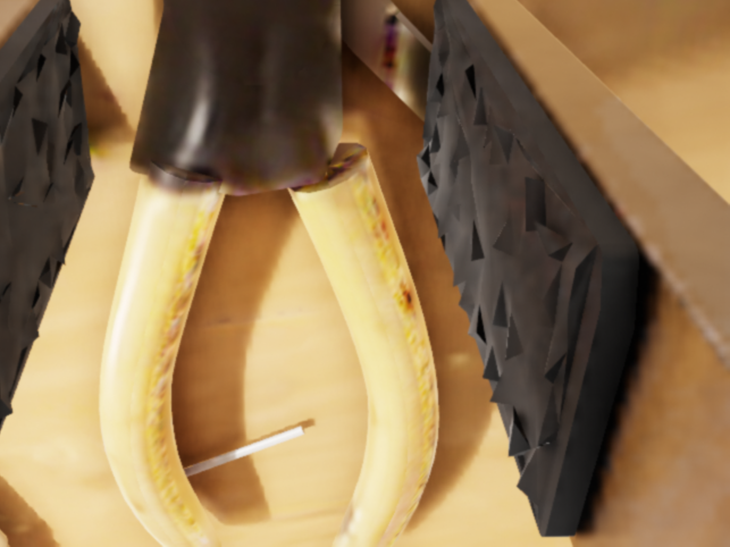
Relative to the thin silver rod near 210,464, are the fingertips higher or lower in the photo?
higher
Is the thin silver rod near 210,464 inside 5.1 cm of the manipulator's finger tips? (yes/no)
no
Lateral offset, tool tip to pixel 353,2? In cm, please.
right: 1.1 cm
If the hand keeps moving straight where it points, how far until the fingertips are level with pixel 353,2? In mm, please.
12 mm
